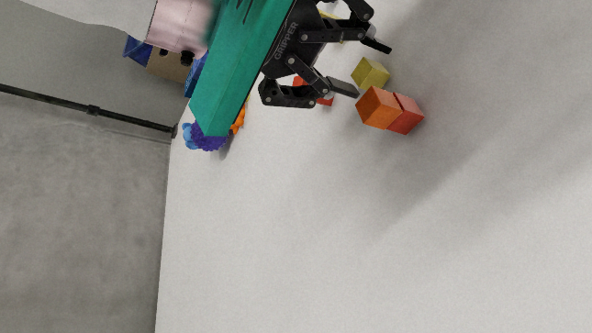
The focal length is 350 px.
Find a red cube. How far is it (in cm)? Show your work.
Pixel: (411, 110)
Edges: (399, 132), (411, 98)
Apparent size = √((411 - 399)² + (132 - 98)²) = 36 px
Physical size ≈ 3.4 cm
Distance = focal length × physical size / apparent size = 350 × 3.4 / 36 = 33.1 cm
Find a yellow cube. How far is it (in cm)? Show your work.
Pixel: (368, 71)
Edges: (356, 66), (383, 84)
Apparent size = √((383 - 356)² + (84 - 66)²) = 32 px
Physical size ≈ 3.5 cm
Distance = focal length × physical size / apparent size = 350 × 3.5 / 32 = 38.3 cm
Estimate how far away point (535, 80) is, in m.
0.243
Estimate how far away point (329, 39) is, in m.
0.324
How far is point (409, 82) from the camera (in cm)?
34.6
